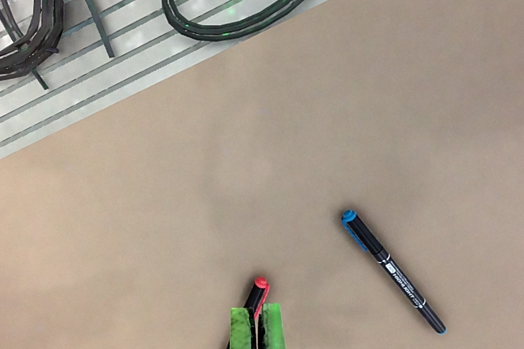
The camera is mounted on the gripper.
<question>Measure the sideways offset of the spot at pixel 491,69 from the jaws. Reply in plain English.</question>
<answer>The arm's lateral step to align the jaws with the spot at pixel 491,69 is 16.7 cm right.</answer>
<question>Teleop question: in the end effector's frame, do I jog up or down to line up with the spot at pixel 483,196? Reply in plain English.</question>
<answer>In the gripper's frame, pointing straight at the spot at pixel 483,196 requires the gripper to move up.</answer>
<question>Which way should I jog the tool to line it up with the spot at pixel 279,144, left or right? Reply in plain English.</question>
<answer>The lateral correction needed for the spot at pixel 279,144 is to the right.</answer>
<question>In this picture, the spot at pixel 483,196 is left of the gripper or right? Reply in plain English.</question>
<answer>To line up with the spot at pixel 483,196, the gripper must shift right.</answer>
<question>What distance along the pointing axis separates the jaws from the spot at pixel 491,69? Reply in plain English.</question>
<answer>In the gripper's forward direction, the gap from the tips to the spot at pixel 491,69 measures 11.0 cm.</answer>
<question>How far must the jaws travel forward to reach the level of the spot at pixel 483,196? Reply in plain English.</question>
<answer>The forward distance from the fingertips along the tool axis to the spot at pixel 483,196 is 11.0 cm.</answer>
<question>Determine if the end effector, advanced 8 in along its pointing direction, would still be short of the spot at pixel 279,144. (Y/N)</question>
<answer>N.</answer>
